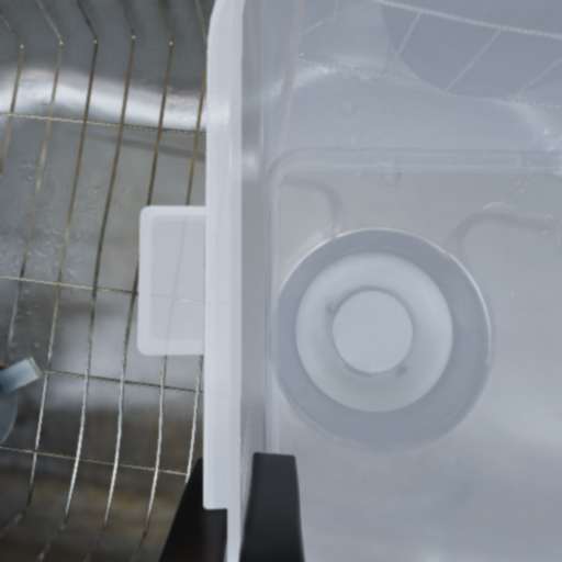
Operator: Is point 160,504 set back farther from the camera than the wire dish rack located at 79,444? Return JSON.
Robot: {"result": true}
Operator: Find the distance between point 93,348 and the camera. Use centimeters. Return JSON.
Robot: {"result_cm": 34.8}
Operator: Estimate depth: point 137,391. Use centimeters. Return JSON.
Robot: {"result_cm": 34.8}
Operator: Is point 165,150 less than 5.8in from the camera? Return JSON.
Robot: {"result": false}
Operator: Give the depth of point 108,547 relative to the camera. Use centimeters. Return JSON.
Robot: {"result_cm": 30.5}
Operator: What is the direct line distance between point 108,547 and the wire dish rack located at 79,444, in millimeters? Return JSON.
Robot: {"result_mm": 97}
